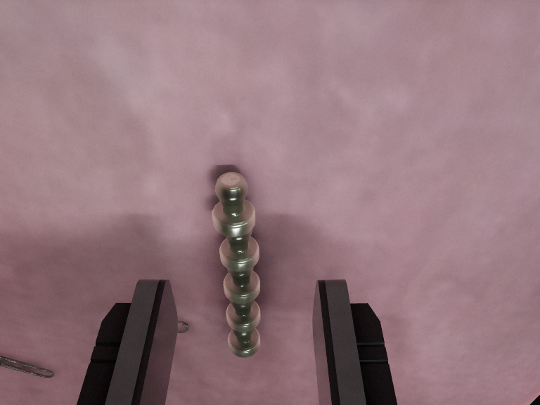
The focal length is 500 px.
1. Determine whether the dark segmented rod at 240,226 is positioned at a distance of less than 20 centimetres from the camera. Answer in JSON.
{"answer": true}
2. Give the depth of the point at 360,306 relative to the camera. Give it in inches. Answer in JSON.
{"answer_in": 4.5}
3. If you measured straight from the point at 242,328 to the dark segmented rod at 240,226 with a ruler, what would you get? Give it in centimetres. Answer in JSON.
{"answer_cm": 5.0}
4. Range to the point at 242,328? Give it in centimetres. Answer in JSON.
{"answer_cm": 16.3}
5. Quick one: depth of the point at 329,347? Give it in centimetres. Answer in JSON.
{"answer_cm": 10.3}
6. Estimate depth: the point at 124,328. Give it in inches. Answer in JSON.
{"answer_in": 4.4}
